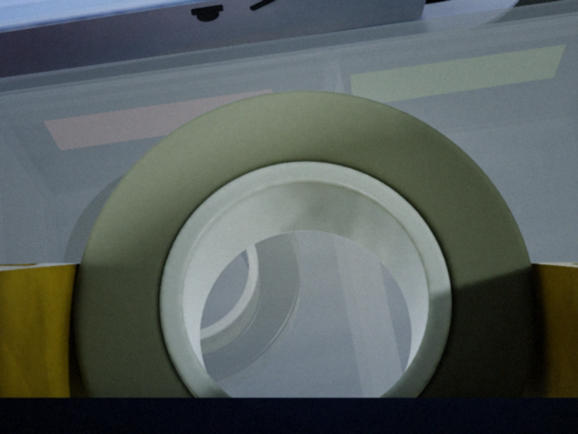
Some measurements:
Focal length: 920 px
Operator: How much distance separates the camera from the point at <310, 194>? Reply in plain English.
Robot: 11.6 cm from the camera.
Operator: Report the depth value at the point at <439, 200>. Reply in plain English.
Robot: Looks like 11.2 cm.
Operator: Report the point-to-point distance between the point at <298, 151> and the olive tape roll at <400, 178>. Reply in plain English.
Robot: roughly 1.3 cm
Operator: how far away is the point at <298, 151> from the camera in this shot
Reply in plain English.
Robot: I'd say 11.4 cm.
Operator: Guess how far the olive tape roll at <400, 178> is from the lens. Reply in plain English.
Robot: I'd estimate 11.3 cm.
Operator: Determine the distance from the point at <208, 413> to the point at <197, 342>. Reply in plain English.
Robot: The distance is about 8.8 cm.
Operator: which is deeper the point at <208, 413> or the point at <197, 342>
Reply in plain English.
Robot: The point at <197, 342>, I'd say.
Operator: please estimate depth for the point at <146, 317>
Reply in plain English.
Robot: I'd estimate 10.7 cm.
